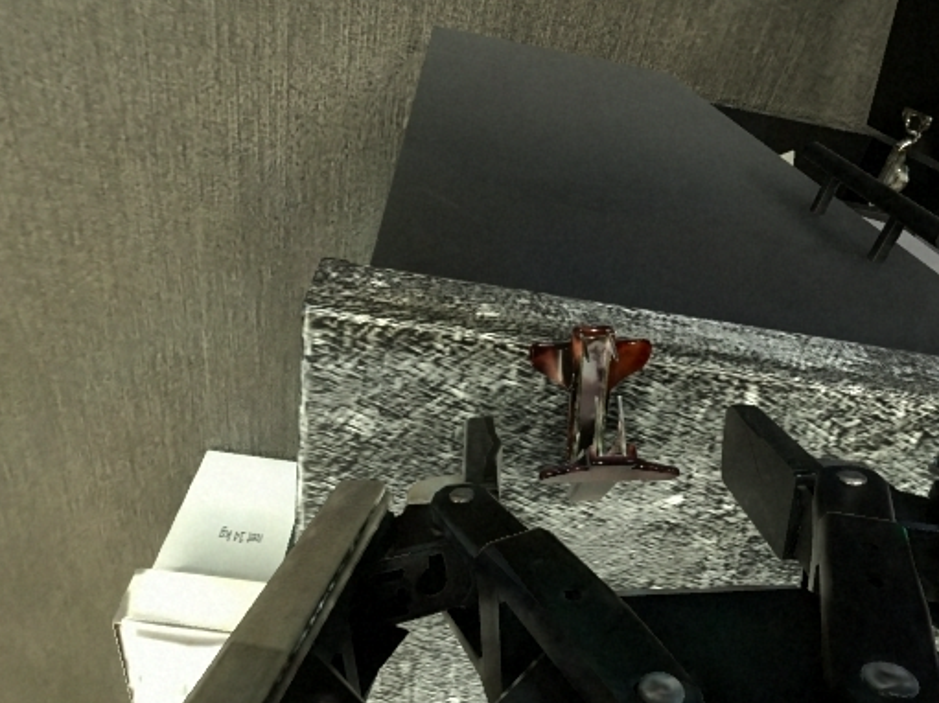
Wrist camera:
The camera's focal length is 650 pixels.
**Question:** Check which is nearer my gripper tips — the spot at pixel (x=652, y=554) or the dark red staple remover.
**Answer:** the dark red staple remover

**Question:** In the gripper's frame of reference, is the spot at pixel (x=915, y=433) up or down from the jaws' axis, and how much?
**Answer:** 2.0 centimeters down

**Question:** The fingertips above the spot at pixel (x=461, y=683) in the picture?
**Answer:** yes

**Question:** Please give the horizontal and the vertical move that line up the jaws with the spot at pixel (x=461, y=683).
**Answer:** 4.2 centimeters to the left, 16.4 centimeters down

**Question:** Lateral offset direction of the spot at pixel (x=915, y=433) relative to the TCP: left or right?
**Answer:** right

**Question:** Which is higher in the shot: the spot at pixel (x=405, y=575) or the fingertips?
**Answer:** the fingertips

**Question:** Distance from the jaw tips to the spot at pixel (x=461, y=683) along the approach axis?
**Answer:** 7.6 centimeters

